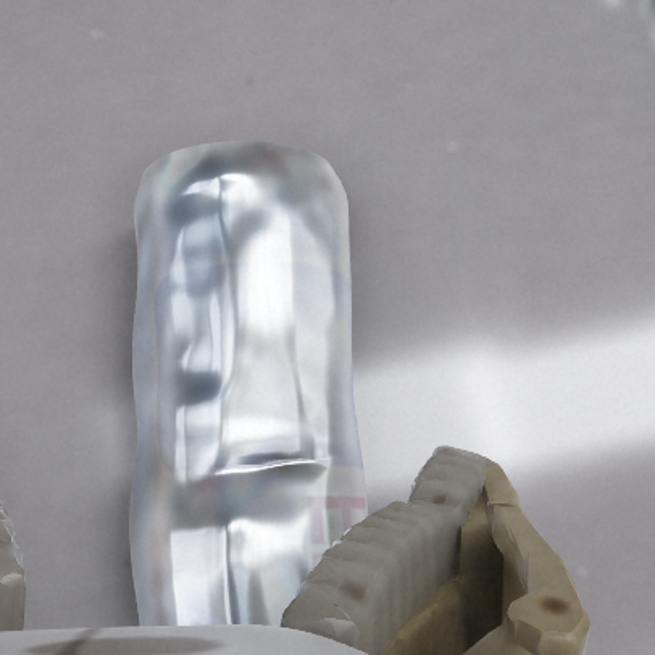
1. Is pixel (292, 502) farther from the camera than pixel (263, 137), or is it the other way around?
That's pixel (263, 137).
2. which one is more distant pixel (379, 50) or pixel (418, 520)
Pixel (379, 50) sits farther back.
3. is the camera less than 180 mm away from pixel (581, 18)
no
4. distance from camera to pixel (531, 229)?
It's about 259 mm away.
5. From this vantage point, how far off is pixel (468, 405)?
Roughly 246 mm from the viewpoint.
